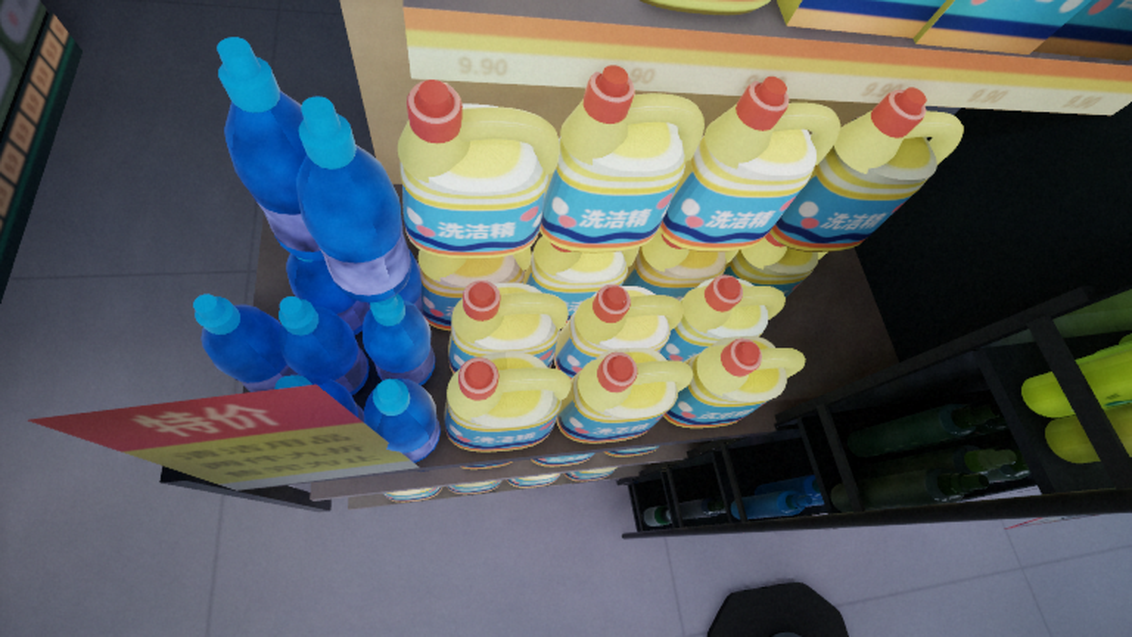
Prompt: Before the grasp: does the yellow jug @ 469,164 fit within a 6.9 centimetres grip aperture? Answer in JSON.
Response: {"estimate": false}

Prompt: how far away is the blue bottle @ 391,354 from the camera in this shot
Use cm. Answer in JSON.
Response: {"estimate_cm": 58.5}

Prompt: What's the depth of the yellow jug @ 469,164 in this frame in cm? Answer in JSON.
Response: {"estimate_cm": 43.3}

